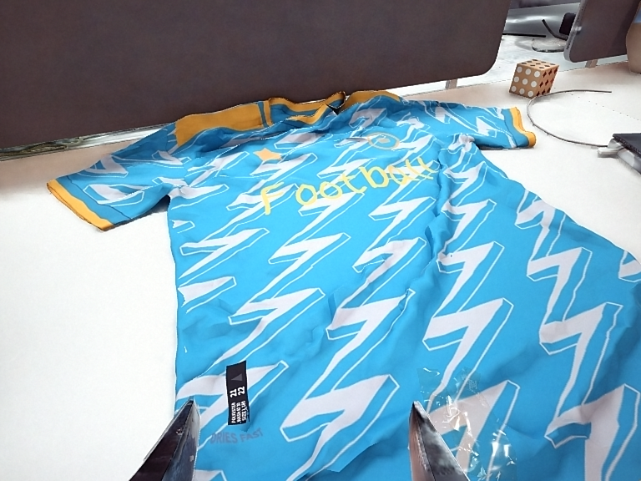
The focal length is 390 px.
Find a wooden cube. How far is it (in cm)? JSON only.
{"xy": [537, 82], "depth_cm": 76.6}
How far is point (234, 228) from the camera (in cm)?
46.1
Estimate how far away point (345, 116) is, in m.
0.669
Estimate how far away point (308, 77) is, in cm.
71.0
